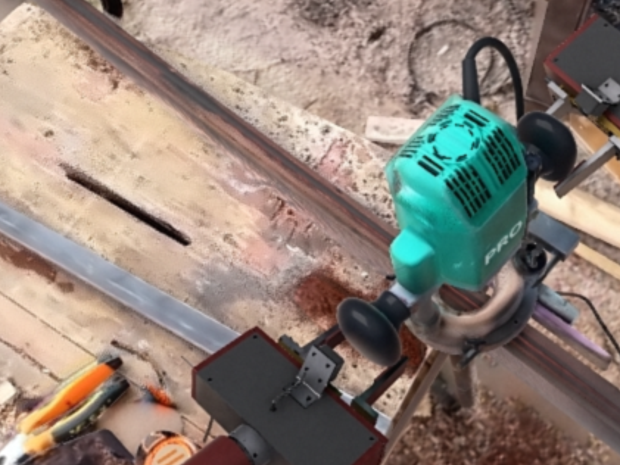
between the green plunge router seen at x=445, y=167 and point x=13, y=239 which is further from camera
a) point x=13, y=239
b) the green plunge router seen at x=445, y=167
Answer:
a)
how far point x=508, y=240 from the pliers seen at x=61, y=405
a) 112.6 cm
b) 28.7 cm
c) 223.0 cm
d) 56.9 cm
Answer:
d)
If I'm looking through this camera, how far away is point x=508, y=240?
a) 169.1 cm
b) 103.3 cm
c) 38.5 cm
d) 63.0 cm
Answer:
d)
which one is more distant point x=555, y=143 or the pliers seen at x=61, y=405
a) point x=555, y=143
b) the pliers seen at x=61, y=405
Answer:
b)
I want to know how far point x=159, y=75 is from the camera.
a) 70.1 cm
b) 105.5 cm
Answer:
b)
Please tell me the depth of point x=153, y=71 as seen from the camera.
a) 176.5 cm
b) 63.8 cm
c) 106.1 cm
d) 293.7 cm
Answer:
c)
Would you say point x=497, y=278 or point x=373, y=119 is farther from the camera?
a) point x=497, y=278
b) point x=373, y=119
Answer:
b)
